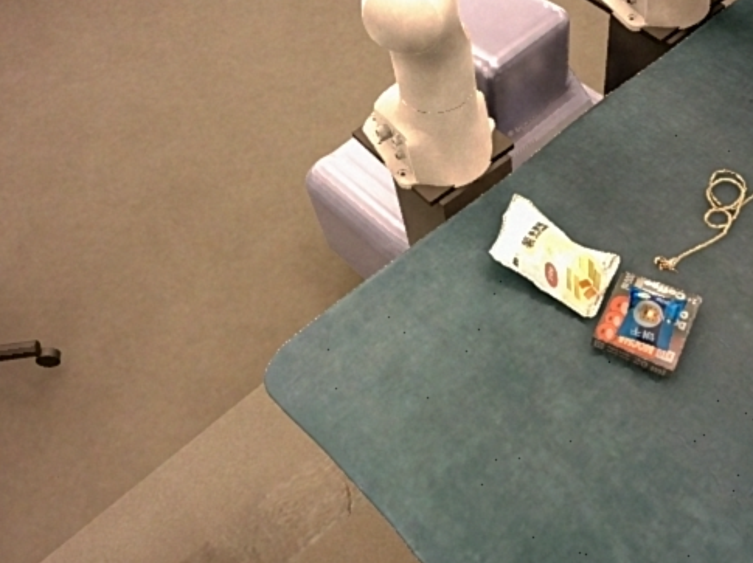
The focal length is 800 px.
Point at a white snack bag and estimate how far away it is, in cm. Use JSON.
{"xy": [534, 238], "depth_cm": 110.2}
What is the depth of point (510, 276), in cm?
113.7
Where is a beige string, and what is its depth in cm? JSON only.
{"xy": [722, 210], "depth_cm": 115.9}
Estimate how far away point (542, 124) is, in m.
1.503
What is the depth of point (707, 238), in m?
1.143
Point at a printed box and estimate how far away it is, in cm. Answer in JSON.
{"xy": [604, 329], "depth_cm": 104.7}
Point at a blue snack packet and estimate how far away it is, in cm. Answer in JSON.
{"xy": [662, 318], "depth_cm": 103.9}
